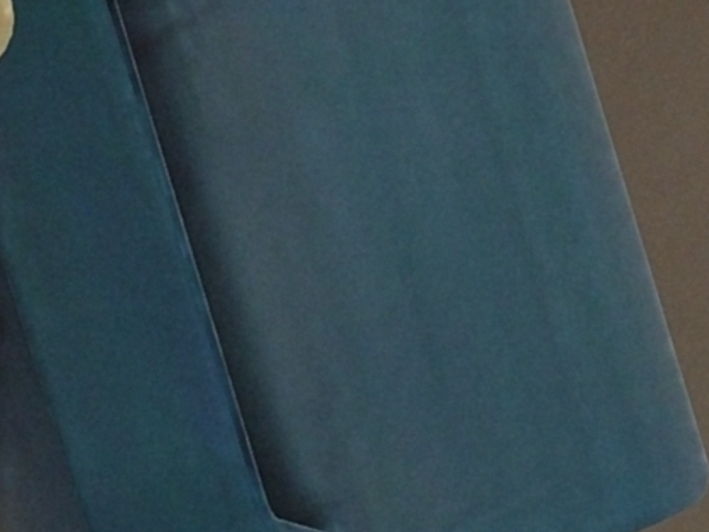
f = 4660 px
Is distance camera to the spot at pixel [203, 316] smaller than 20 cm? Return a boolean.

false

Check whether the distance from the camera to the spot at pixel [0, 214] exceeds 80 cm. Return a boolean.

false

How far is the spot at pixel [592, 196] from me, looking through this camera?

49.4 cm

How far is the spot at pixel [433, 380] from where the picture was taken?

47.6 cm

